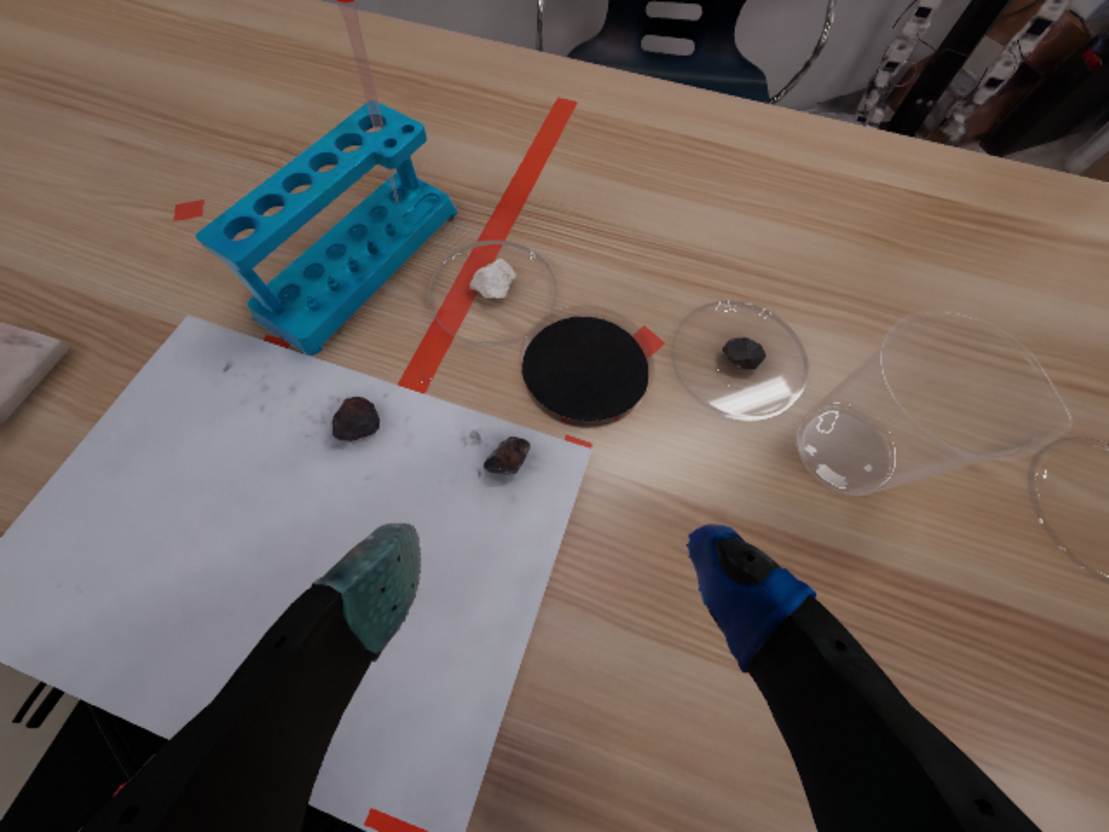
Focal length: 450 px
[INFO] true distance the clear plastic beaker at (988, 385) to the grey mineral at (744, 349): 0.12 m.
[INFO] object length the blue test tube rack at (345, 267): 0.15 m.
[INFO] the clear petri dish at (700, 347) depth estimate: 0.32 m.
